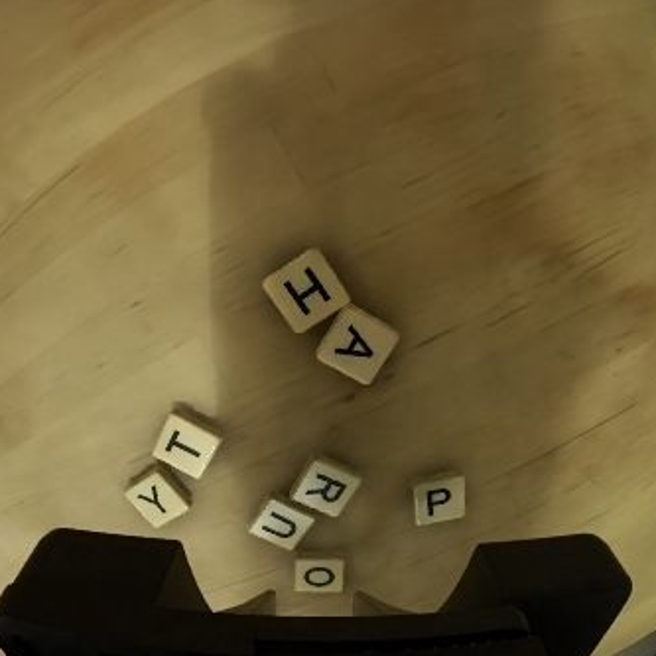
What is the Euclidean distance between point (x=588, y=42) and the letter tile at (x=355, y=343) in millimetres? Return JSON.
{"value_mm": 133}
Estimate how far from the lens the letter tile at (x=355, y=343) is. In millimetres, please. Return JSON.
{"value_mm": 133}
If you measured straight from point (x=203, y=396) to point (x=192, y=485) with a ruler, what would you get in millimetres? Return JSON.
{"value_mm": 35}
Does the camera see point (x=588, y=42) from a shorter distance than point (x=584, y=530)? Return JSON.
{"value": true}
Please tell me the depth of point (x=523, y=180) as seen from the camera. In millimetres, please. Return JSON.
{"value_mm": 128}
How far does the camera sit from point (x=363, y=371) in millimetres? Return JSON.
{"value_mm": 135}
How far back from the lens is point (x=192, y=485) in millimetres? Return JSON.
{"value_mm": 148}
How far back from the lens is point (x=170, y=361) in millimetres? Return JSON.
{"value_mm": 137}
